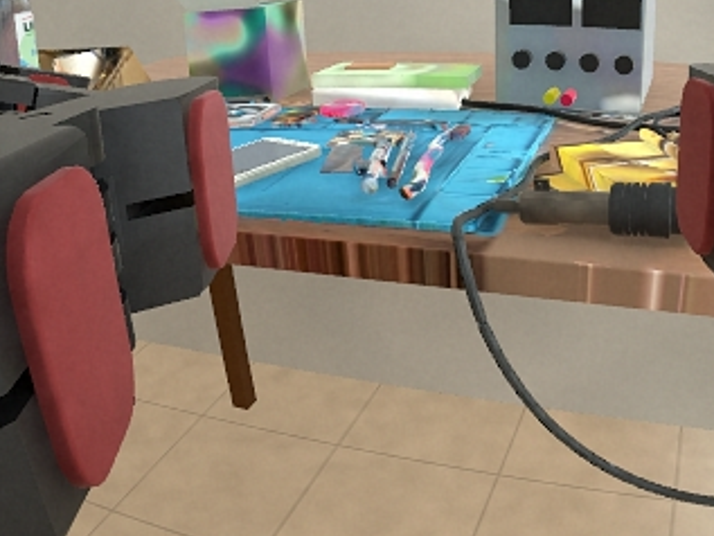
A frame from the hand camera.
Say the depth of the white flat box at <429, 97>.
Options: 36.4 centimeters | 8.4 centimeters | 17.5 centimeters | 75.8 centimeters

75.8 centimeters

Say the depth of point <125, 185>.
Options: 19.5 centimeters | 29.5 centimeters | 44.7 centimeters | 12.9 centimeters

12.9 centimeters

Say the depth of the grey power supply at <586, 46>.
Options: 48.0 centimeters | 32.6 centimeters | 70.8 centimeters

70.8 centimeters

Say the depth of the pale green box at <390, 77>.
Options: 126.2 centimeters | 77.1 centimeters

77.1 centimeters

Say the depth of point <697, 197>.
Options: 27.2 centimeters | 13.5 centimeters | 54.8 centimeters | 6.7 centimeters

13.5 centimeters

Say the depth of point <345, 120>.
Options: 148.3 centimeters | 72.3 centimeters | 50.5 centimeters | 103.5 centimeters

72.3 centimeters

